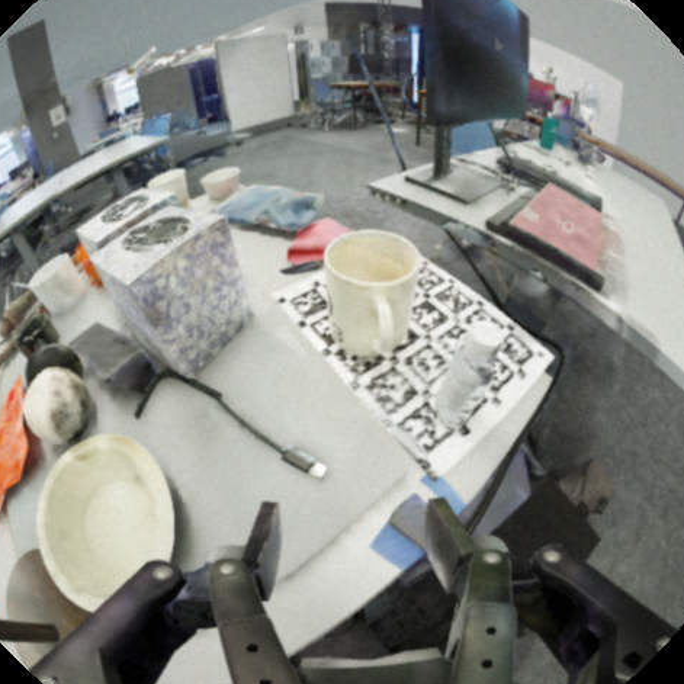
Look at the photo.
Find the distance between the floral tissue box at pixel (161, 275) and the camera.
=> 212 mm
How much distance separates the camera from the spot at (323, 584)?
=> 178 mm
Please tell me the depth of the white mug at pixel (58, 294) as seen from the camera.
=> 344 mm
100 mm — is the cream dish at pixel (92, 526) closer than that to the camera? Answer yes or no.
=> no
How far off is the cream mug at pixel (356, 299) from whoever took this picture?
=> 252 mm
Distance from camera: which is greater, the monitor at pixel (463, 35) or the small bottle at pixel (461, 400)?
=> the monitor
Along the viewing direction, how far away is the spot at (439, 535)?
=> 92 mm
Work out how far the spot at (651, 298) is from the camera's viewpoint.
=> 369 mm
